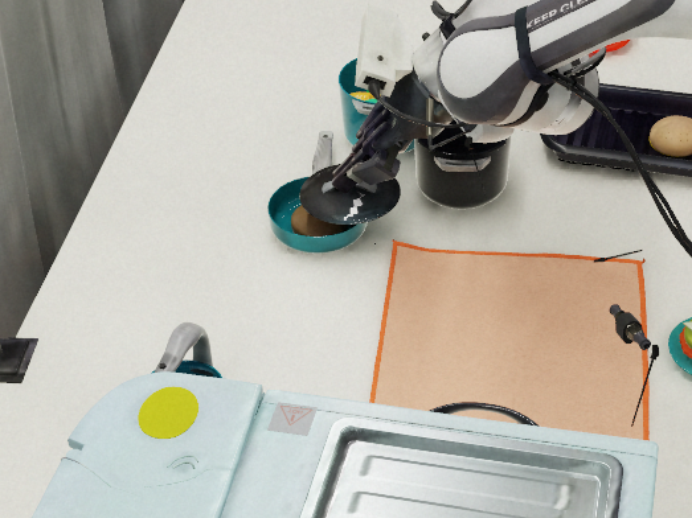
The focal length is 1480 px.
distance the spot at column 44, row 132 and the spot at column 275, row 341
[meters]
Approximately 0.53 m
Which one is deeper in the image, the spot at column 13, row 387 or the spot at column 320, row 516?
The spot at column 13, row 387
How far into the scene is the spot at column 314, row 194, counting from the camera? [meters]
Approximately 1.65 m
depth from camera for the spot at column 631, row 358
[meters]
Approximately 1.51 m
From where this photo was taken, how far away is the spot at column 275, row 341? [meters]
Approximately 1.56 m
Say the depth of the spot at column 181, row 333. [meters]
Approximately 1.39 m
